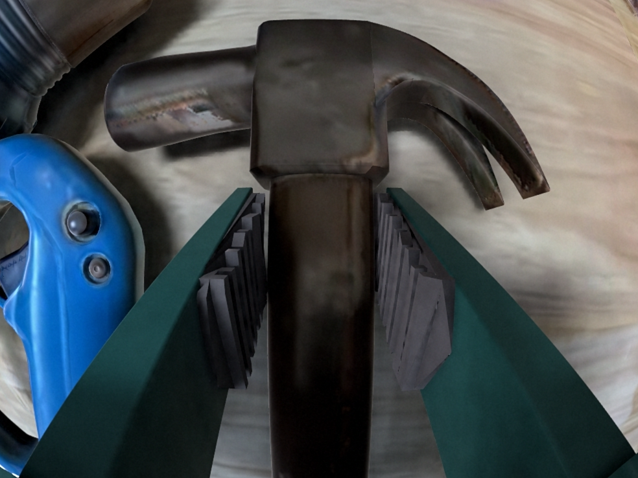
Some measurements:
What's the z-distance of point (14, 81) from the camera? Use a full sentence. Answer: Point (14, 81) appears at a camera distance of 2.5 inches.
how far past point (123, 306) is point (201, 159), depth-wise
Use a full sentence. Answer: The camera's distance to point (201, 159) is greater than its distance to point (123, 306) by 1.1 inches.
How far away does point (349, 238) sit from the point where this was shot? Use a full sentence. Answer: In this image, the depth of point (349, 238) is roughly 2.9 inches.
